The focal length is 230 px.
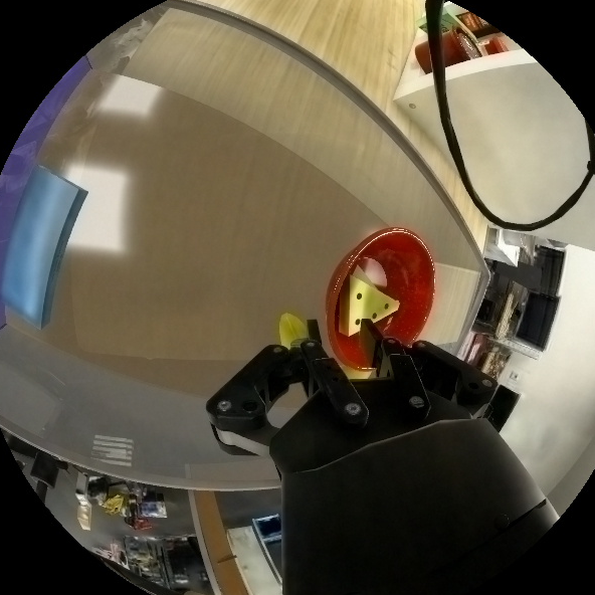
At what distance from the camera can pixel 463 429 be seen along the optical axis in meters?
0.04

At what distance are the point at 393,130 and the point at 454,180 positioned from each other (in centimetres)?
31.1

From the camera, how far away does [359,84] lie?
188 mm

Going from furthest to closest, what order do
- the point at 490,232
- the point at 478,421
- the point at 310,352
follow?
the point at 490,232, the point at 310,352, the point at 478,421

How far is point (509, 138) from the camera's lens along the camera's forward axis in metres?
0.15

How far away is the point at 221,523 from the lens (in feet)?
3.30

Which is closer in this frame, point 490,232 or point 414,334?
point 414,334

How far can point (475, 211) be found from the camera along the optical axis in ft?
1.15

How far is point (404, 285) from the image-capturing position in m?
0.28

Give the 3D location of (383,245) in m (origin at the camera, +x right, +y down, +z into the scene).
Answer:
(0.097, -0.059, 0.243)

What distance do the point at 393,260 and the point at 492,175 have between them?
250 mm

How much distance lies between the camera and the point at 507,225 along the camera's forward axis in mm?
88

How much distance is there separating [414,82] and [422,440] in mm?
361

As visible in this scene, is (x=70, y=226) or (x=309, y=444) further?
(x=70, y=226)

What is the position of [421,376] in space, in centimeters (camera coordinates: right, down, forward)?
(7.7, 4.9, 12.1)

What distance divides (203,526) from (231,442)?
1879 millimetres

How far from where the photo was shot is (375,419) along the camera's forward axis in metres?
0.07
